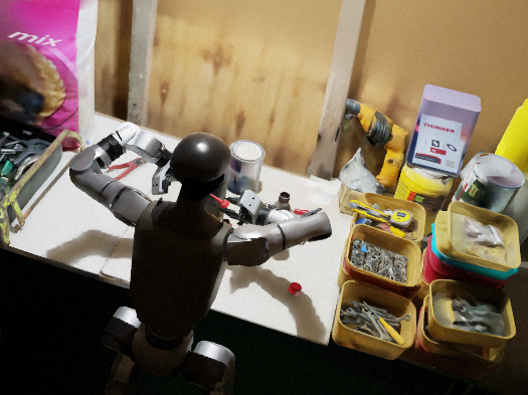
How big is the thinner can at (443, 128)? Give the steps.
Real size ≈ 24.6 cm
Endpoints: (432, 171), (454, 90)
Size in pixels = √((454 − 432)² + (171 − 90)²) = 84 px
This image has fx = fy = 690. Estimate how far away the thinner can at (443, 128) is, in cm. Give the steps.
Distance from the camera = focal length × real size / size in pixels = 690 × 24.6 / 84 = 202.1 cm
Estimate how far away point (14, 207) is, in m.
1.810
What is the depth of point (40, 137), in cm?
206.8
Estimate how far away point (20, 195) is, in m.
1.866
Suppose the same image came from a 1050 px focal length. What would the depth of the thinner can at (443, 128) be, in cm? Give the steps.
Distance from the camera = focal length × real size / size in pixels = 1050 × 24.6 / 84 = 307.5 cm
